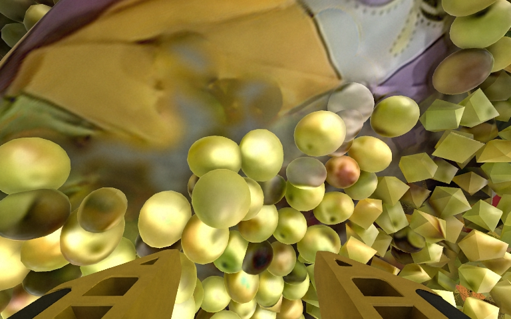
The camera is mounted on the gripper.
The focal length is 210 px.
Q: How should the TCP move, along its own three axes, to reach the green plum at (225,197)?
A: Left: 1.5 cm, then up: 0.3 cm, then forward: 4.2 cm
Q: Lateral offset direction of the yellow plum at (86,249) relative to the TCP: left or right?
A: Left
Q: on the wrist cam picture how far up or down is the spot at pixel (11,163) from where the fingers aim
A: Up: 2.5 cm
